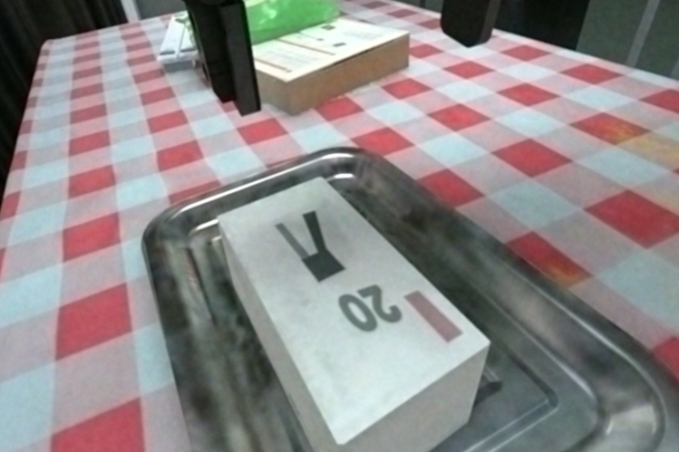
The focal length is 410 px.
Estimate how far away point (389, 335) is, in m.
0.143
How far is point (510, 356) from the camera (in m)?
0.188
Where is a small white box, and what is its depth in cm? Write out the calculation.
Position in the image: (312, 252)
Opposite edges: (299, 184), (428, 451)
Span in pixels = √((428 − 299)² + (451 − 184)²) = 297 px
True span ≈ 12.7 cm
Depth = focal length × true span ÷ span in pixels = 410 × 12.7 ÷ 297 = 17.5 cm
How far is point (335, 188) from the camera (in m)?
0.306
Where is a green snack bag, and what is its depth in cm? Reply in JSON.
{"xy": [270, 24], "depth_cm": 49.2}
